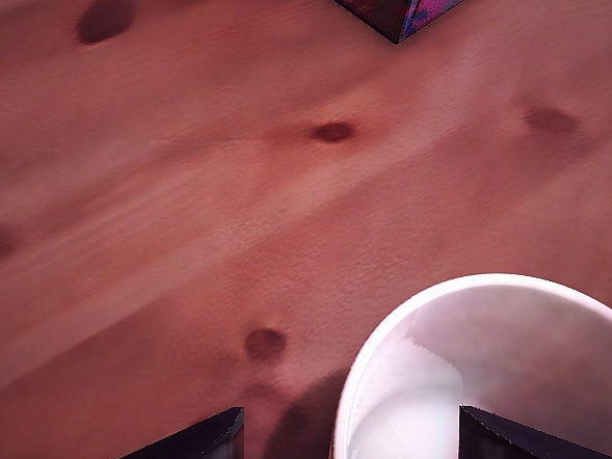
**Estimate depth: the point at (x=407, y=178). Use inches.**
9.4 inches

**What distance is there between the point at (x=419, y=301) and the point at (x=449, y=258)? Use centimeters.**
10.4 centimeters

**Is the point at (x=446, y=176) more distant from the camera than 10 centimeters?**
Yes

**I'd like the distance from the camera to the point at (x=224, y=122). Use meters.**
0.247 meters

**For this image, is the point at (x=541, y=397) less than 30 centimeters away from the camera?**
Yes

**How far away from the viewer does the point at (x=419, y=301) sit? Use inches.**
4.8 inches

